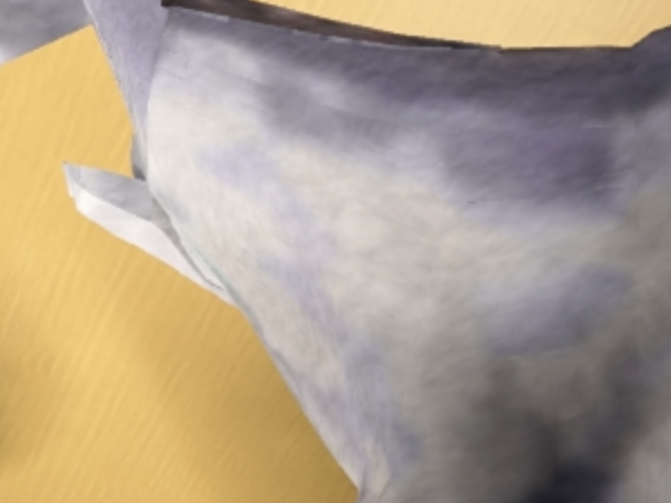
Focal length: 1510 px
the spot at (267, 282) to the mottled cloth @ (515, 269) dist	2.8 cm.
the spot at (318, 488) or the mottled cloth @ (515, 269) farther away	The spot at (318, 488).
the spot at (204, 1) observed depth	15.2 cm.
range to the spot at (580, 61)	13.9 cm.
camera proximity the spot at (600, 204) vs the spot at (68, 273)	The spot at (600, 204).
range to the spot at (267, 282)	15.6 cm.
